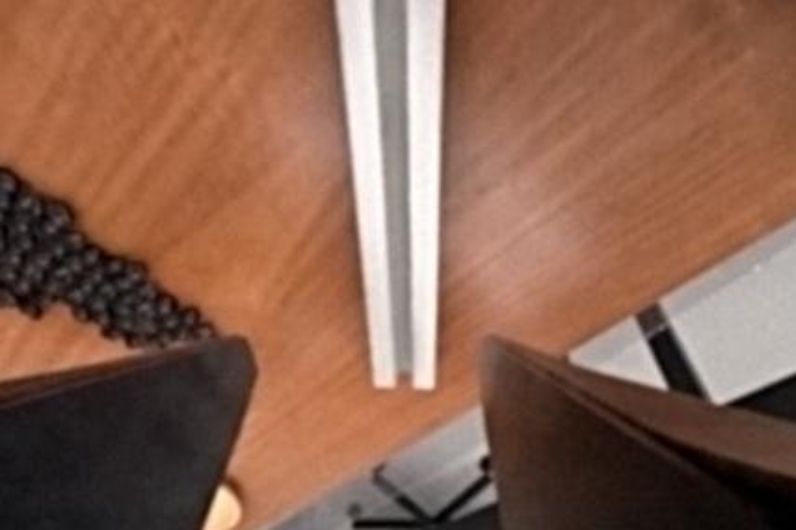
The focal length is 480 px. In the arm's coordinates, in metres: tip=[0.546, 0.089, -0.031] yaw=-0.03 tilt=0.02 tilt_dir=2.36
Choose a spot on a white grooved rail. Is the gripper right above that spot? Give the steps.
White grooved rail: pixel (393, 222)
Spot straight below the gripper: (381, 234)
Error right in the picture ≈ 0.003 m
Error up in the picture ≈ 0.002 m
Picture right, in the arm's axes = (cos(yaw), sin(yaw)) = (cos(-0.03), sin(-0.03)) = (1.000, -0.030)
Picture up, in the arm's axes = (-sin(yaw), cos(yaw)) = (0.030, 1.000)
Move = error right * picture right + error up * picture up = 0.003 * (1.000, -0.030) + 0.002 * (0.030, 1.000) = (0.003, 0.002) m
Target = tip + move = (0.546, 0.089) + (0.003, 0.002) = (0.549, 0.091) m
Length of the move = sqrt(0.003^2 + 0.002^2) = 0.004 m
Lined up (within 0.02 m)? 0.004 < 0.02, so yes
